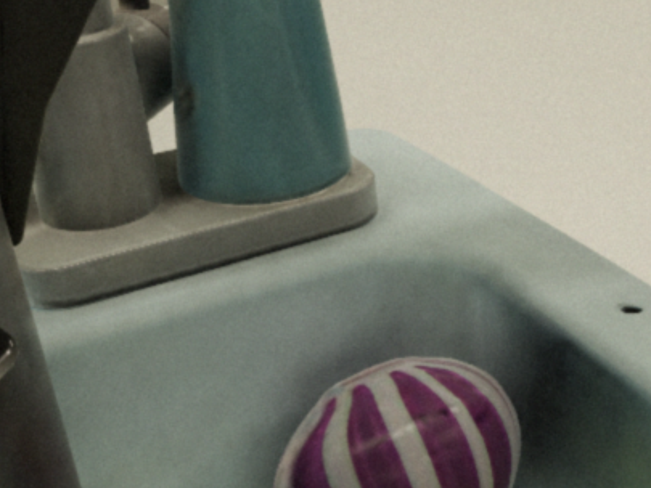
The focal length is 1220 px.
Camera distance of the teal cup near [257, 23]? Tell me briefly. The range from the camera to the teal cup near [257, 23] is 0.268 m.
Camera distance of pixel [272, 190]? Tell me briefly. The range from the camera to pixel [272, 190] is 0.281 m.
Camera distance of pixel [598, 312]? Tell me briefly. The range from the camera to pixel [598, 312] is 0.244 m.
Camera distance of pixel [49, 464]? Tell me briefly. The range from the camera to pixel [49, 464] is 0.161 m.
